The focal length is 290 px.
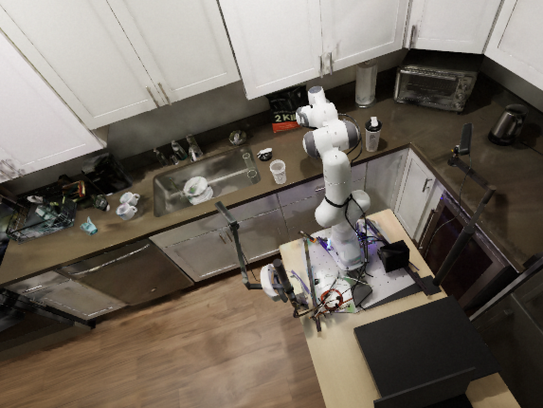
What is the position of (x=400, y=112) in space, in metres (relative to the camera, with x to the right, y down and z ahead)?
(0.875, -0.621, 1.981)

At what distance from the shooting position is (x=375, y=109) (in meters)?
2.04

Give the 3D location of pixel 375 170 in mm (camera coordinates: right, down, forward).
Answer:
(696, -225, 1956)

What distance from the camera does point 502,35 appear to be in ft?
4.43

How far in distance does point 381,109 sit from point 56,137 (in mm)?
1971

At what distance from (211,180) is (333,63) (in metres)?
1.20

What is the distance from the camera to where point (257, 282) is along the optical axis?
2.47 m

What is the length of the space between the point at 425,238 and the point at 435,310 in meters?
0.92

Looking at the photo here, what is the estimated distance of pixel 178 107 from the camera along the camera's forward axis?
1925 millimetres

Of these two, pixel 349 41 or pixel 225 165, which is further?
pixel 225 165

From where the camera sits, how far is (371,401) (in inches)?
47.14

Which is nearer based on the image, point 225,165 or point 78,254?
point 78,254

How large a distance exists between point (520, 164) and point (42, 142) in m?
2.53

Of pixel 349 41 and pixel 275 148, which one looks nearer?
pixel 349 41

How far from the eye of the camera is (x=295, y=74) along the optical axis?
1.60 metres

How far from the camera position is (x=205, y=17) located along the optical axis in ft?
4.23

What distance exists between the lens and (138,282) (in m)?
2.19
